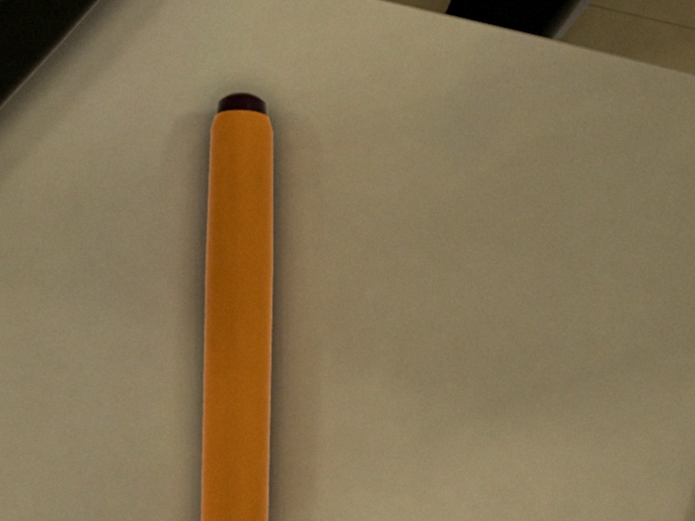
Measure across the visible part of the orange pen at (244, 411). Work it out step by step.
True span ≈ 1.0 cm
Endpoints: (203, 411), (270, 412)
Span in pixels = √((270 - 203)² + (412 - 411)²) = 67 px
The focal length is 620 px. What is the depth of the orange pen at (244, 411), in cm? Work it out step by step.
Distance from the camera = focal length × true span / span in pixels = 620 × 1.0 / 67 = 9.3 cm
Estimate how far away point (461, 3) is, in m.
0.468
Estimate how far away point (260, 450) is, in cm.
9.6
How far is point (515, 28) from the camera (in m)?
0.449
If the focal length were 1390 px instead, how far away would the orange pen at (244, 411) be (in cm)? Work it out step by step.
Distance from the camera = focal length × true span / span in pixels = 1390 × 1.0 / 67 = 20.7 cm
